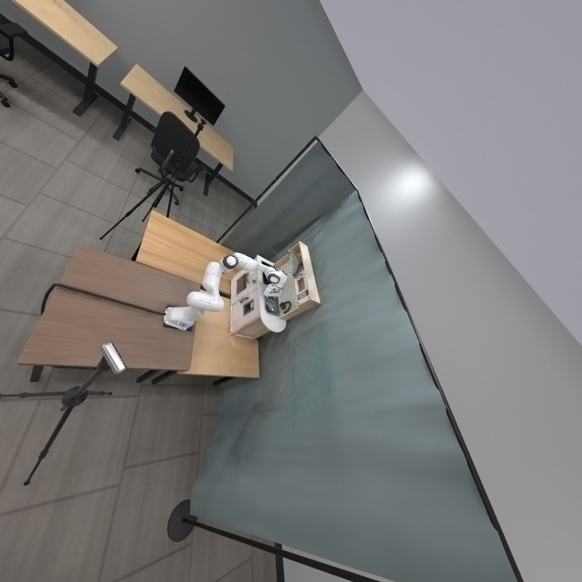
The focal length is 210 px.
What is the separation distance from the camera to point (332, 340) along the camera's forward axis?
58.49 inches

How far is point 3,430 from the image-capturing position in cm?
133.4

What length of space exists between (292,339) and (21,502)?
1.938 metres

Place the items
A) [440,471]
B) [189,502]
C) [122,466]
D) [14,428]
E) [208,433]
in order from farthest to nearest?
[208,433], [189,502], [122,466], [14,428], [440,471]

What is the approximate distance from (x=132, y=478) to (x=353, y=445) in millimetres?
1779

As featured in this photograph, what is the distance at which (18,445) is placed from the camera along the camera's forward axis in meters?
1.348

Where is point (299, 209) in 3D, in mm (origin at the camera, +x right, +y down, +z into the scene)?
(91, -852, 2205)

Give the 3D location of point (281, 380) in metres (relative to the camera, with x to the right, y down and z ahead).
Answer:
(-0.081, 0.770, 1.809)

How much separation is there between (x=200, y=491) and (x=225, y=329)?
1349 millimetres

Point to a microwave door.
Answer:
(301, 284)

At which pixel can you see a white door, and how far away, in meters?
(251, 301), 1.922 meters

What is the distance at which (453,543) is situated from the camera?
2.376 feet

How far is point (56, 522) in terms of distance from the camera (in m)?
1.326

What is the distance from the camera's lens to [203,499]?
1.709m

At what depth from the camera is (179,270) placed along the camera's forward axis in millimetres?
1916

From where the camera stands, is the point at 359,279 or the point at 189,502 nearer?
the point at 359,279

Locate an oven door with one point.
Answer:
[237,287]

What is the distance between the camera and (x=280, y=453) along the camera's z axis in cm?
144.0

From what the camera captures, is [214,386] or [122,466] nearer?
[122,466]

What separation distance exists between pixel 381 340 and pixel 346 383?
33.3cm

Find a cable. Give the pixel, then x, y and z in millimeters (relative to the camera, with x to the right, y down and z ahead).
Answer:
(160, 313), at (-944, 161, 1523)
